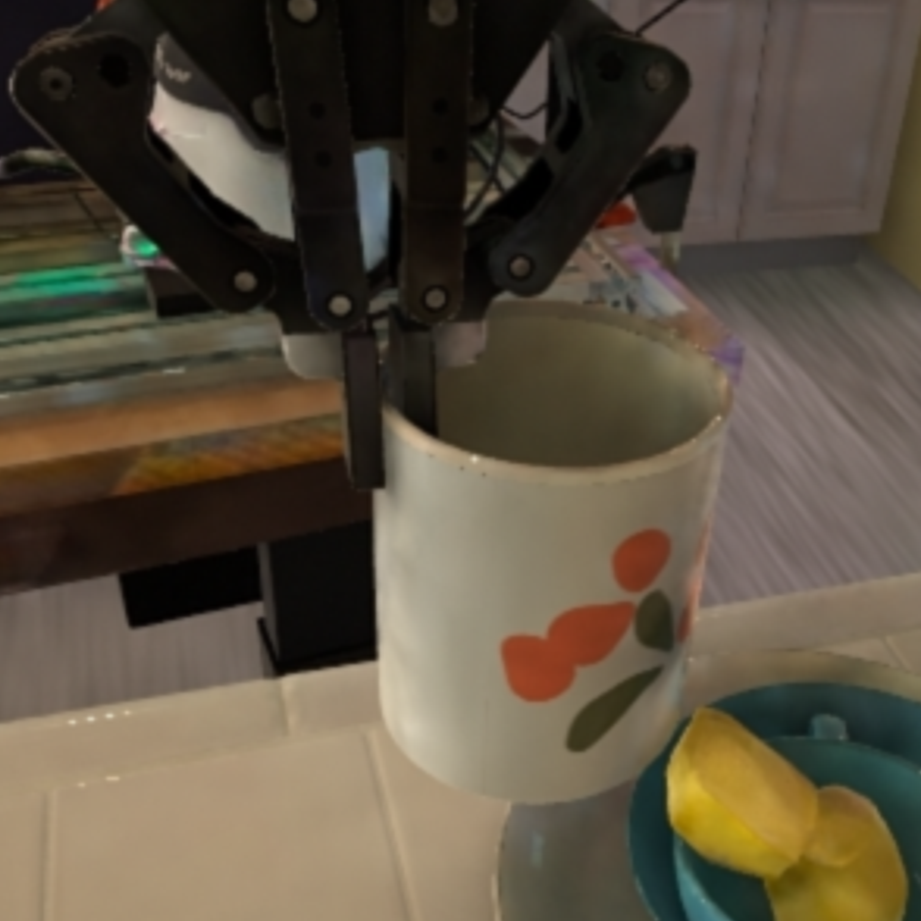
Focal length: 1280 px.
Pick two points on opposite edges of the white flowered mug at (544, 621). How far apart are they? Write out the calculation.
Real size ≈ 12.6 cm
Edges: (536, 801), (559, 301)
Size in the image = √((559 - 536)² + (801 - 301)²) = 501 px
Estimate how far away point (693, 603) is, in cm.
31.3
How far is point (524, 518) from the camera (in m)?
0.267
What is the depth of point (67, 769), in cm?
45.9
